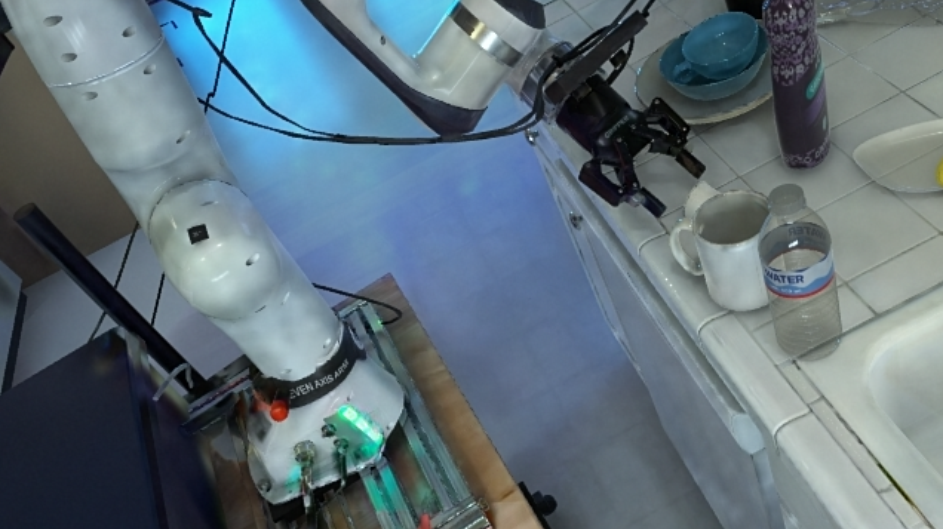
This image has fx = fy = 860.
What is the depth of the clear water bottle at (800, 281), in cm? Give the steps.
True size ≈ 6.2 cm
Edge pixels: (765, 287), (835, 276)
Size in pixels = sqrt((835 - 765)^2 + (287 - 276)^2) = 71 px
Distance from the camera = focal length * true size / size in pixels = 860 * 6.2 / 71 = 75.1 cm
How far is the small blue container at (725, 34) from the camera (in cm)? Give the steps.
True size ≈ 10.3 cm
Edge pixels: (682, 51), (757, 41)
Size in pixels = sqrt((757 - 682)^2 + (51 - 41)^2) = 76 px
Distance from the camera = focal length * true size / size in pixels = 860 * 10.3 / 76 = 116.6 cm
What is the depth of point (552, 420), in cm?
210.2
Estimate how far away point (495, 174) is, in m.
2.824
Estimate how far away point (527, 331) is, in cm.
232.3
